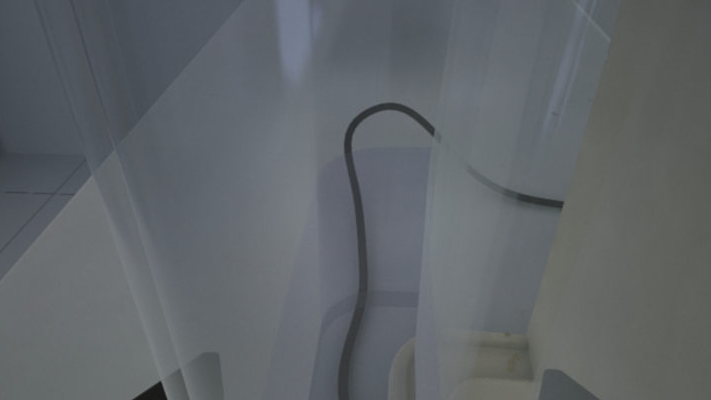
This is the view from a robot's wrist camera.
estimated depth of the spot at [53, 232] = 17 in
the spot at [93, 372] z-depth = 13 in
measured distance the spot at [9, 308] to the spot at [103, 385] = 4 in
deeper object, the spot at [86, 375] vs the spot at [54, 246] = The spot at [54, 246]
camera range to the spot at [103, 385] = 12 in
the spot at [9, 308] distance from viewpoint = 14 in
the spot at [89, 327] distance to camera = 14 in
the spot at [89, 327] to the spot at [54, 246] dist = 4 in
